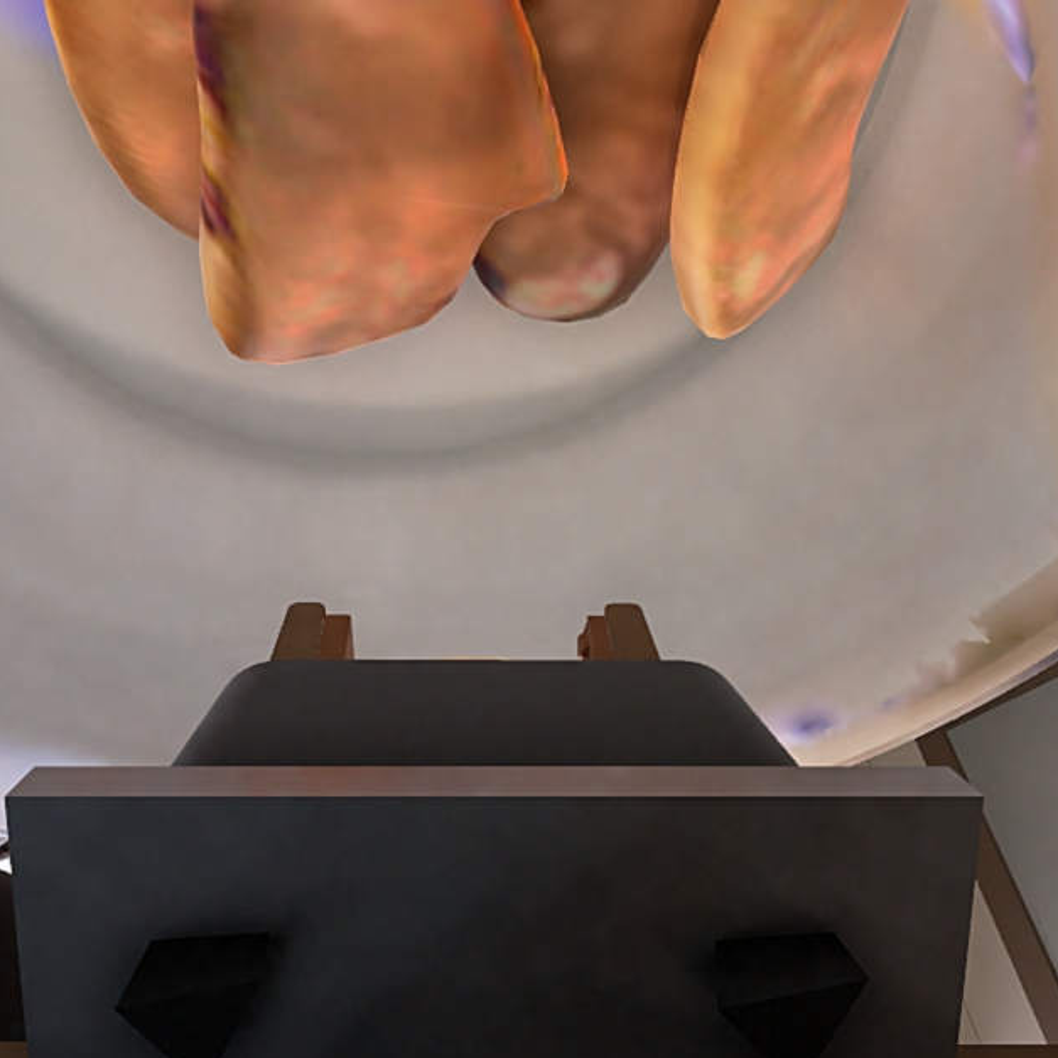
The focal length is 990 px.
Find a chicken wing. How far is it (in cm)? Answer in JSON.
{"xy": [314, 161], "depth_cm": 13.3}
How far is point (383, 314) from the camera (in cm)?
16.0
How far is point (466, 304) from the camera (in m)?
0.187
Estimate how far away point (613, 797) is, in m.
0.027
